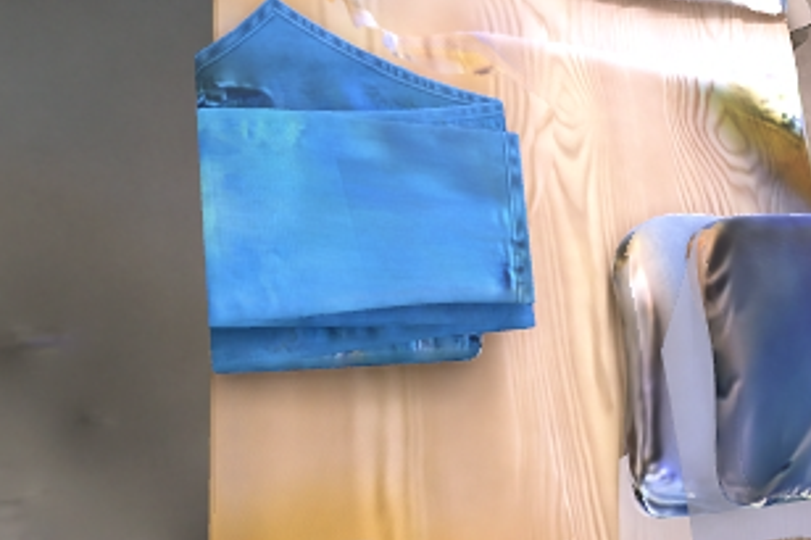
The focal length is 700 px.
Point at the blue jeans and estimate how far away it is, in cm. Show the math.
Pixel: (322, 235)
Edges: (200, 186), (521, 168)
Size in the image = √((521 − 200)² + (186 − 168)²) = 322 px
Actual size ≈ 23.7 cm
Distance = focal length × actual size / size in the image = 700 × 23.7 / 322 = 51.5 cm
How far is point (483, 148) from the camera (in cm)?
54.1
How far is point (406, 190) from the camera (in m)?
0.518
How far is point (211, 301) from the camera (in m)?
0.470
